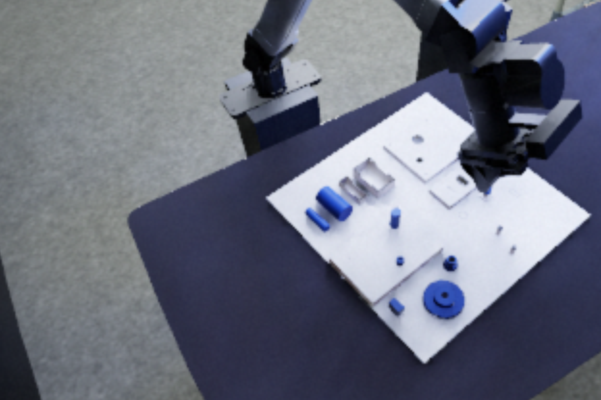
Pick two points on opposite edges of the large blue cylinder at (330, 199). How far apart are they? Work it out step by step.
Physical size ≈ 6.4 cm
Edge pixels: (319, 190), (348, 216)
Size in the image = √((348 - 319)² + (216 - 190)²) = 39 px
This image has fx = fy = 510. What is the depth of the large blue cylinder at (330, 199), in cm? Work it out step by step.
Depth = focal length × physical size / size in the image = 510 × 6.4 / 39 = 83.7 cm
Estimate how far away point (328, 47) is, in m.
2.545
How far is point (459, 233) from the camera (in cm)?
83.4
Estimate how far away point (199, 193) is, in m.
0.894
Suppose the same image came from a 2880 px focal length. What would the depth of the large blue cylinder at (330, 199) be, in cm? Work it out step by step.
Depth = focal length × physical size / size in the image = 2880 × 6.4 / 39 = 472.6 cm
